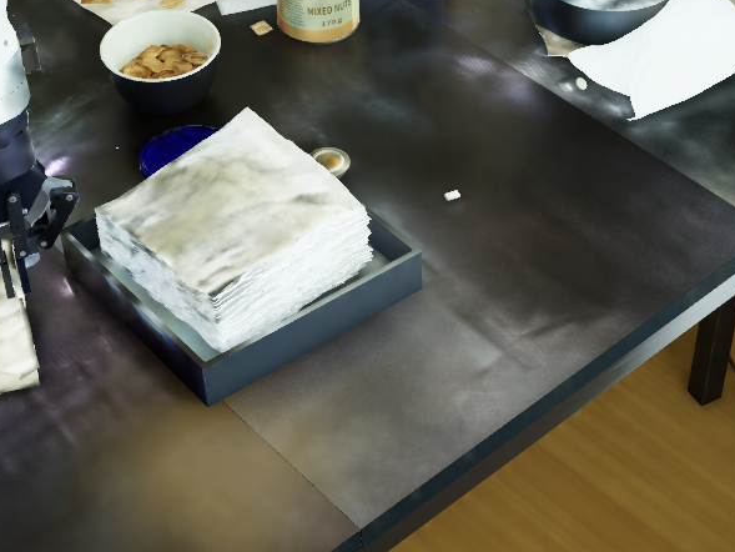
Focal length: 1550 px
* **the white sheet @ (x=669, y=59) distance from lens:** 4.9 ft
* **range to the napkin @ (x=211, y=239):** 4.1 ft
* **the spot at (x=222, y=366) camera range:** 4.0 ft
* **the spot at (x=666, y=482) depth estimate:** 6.9 ft
